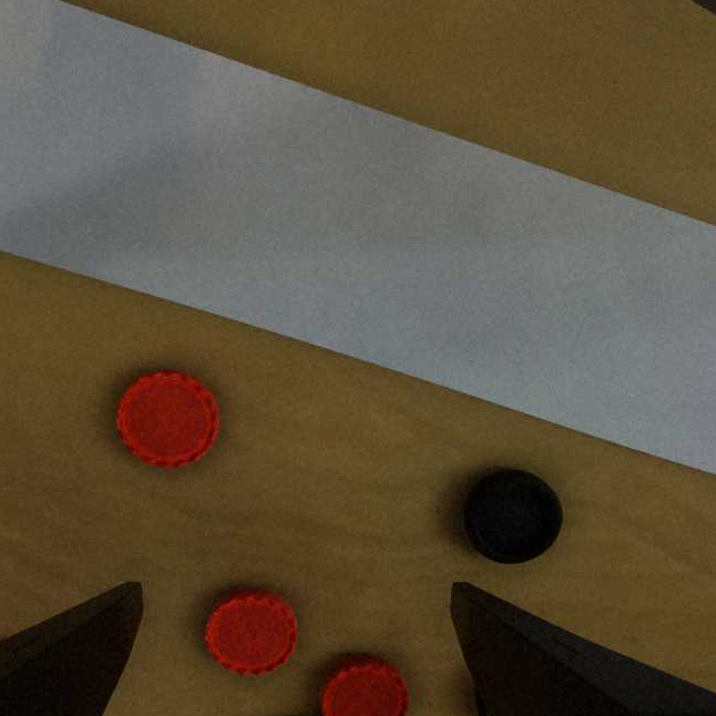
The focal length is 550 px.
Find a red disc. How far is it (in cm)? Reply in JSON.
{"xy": [156, 426], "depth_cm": 17.4}
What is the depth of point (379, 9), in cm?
15.3
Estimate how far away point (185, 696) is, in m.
0.20
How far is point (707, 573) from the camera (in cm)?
19.3
